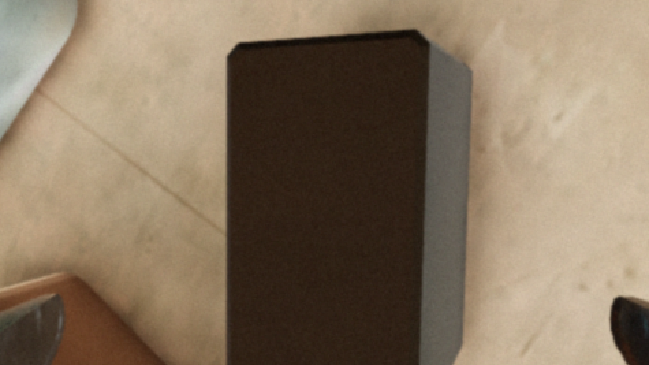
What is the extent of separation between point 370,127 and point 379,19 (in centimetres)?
9.2

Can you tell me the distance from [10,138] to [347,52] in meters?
0.182

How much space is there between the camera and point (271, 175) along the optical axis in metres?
0.176

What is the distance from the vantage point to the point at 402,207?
0.167m

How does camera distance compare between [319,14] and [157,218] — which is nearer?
[319,14]

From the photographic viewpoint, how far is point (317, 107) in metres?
0.172

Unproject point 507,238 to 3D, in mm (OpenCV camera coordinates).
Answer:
(58, 18, 242)

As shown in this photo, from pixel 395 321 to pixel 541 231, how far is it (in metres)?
0.088

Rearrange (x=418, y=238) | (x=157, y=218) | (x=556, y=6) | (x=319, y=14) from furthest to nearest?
1. (x=157, y=218)
2. (x=319, y=14)
3. (x=556, y=6)
4. (x=418, y=238)

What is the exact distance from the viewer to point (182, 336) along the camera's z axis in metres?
0.280

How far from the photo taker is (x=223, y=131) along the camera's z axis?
0.884 feet

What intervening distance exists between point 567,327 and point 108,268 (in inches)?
6.48

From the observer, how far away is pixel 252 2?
263 mm

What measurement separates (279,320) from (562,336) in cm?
10.6

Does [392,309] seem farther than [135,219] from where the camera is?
No

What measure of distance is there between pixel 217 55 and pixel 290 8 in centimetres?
3.1

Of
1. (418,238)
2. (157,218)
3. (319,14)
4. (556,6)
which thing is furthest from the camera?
(157,218)

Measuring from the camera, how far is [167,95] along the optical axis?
27.5 cm

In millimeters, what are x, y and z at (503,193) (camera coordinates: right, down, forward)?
(56, 3, 242)

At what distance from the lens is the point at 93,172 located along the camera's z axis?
0.287 metres

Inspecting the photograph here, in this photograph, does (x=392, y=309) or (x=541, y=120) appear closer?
(x=392, y=309)

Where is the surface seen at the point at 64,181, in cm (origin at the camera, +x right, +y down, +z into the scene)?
(-9.9, -0.1, 29.1)

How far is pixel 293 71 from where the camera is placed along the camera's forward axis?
173 millimetres
